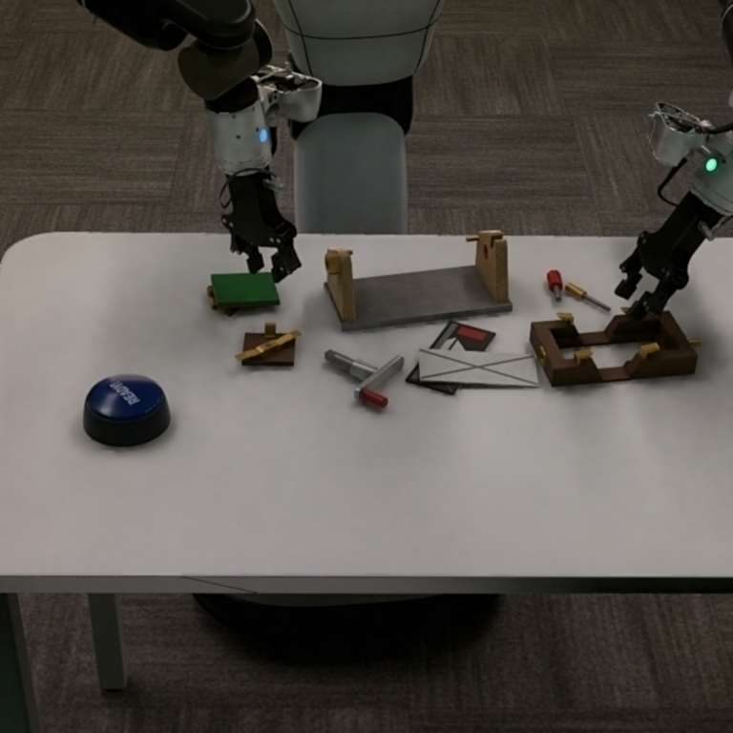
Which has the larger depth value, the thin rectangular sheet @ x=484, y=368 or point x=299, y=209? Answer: point x=299, y=209
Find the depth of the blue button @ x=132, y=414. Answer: 1.41 m
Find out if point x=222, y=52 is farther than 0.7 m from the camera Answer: yes
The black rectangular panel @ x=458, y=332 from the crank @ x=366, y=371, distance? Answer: 0.14 m
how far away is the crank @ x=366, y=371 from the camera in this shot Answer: 1.51 m
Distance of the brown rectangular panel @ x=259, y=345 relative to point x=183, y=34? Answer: 0.33 m
